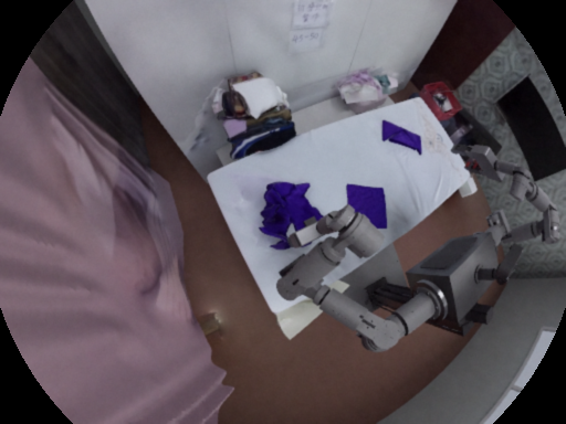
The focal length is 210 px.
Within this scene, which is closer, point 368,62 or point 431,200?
point 431,200

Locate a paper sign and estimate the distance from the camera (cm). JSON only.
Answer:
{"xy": [310, 40], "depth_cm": 95.2}

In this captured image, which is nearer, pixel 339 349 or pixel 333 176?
pixel 333 176

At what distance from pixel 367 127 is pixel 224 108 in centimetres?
87.8

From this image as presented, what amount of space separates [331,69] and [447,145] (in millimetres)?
1109

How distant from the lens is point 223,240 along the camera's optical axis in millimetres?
1727

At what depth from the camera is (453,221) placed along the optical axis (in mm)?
1912

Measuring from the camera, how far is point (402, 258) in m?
1.79

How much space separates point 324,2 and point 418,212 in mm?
1370

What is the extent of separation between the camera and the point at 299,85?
4.342 ft

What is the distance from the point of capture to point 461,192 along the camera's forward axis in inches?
77.34

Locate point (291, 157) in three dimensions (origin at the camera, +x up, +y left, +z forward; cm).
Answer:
(29.8, -4.5, 109.3)

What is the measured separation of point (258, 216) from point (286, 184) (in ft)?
0.70

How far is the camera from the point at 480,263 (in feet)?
1.50

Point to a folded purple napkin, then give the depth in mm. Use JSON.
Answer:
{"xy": [413, 141], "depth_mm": 1159}

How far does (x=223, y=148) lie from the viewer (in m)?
1.49

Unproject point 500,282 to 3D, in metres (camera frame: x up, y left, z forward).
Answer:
(-0.208, -0.645, 0.337)

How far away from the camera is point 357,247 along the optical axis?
39.7 cm

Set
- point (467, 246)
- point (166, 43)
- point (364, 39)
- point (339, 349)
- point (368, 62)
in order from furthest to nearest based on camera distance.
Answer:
point (339, 349)
point (368, 62)
point (364, 39)
point (166, 43)
point (467, 246)
